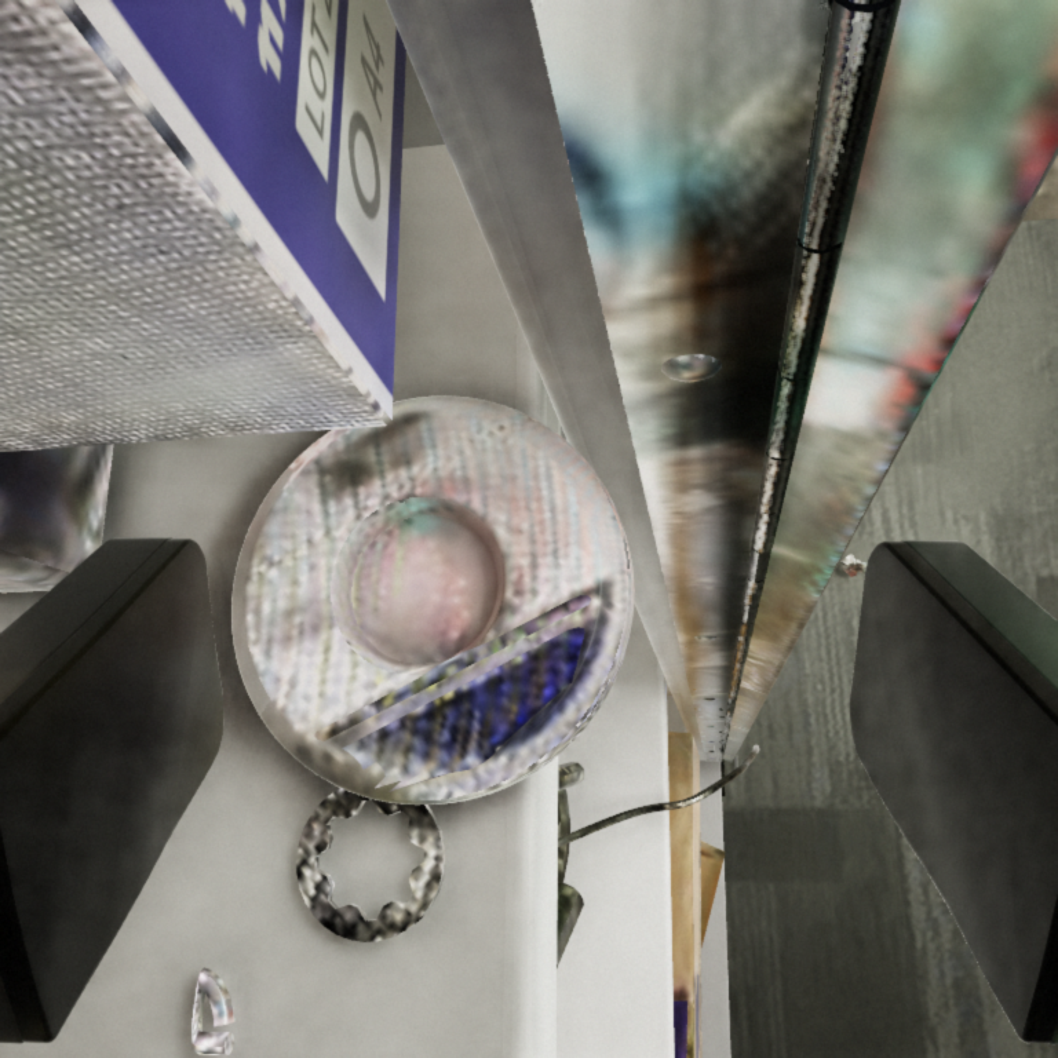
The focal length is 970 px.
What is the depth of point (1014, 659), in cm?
6.4
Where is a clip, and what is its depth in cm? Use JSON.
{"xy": [200, 1042], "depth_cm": 10.2}
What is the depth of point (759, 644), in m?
0.29
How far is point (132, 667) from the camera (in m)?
0.07
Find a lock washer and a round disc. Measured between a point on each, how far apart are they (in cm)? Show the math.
Lock washer: pixel (431, 874), depth ~ 10.3 cm
Round disc: pixel (411, 685), depth ~ 9.9 cm
Difference across the image ~ 2.1 cm
Depth difference = 10.3 - 9.9 = 0.4 cm
Distance = sqrt(difference across the image**2 + depth difference**2) = sqrt(2.1**2 + 0.4**2) = 2.1 cm
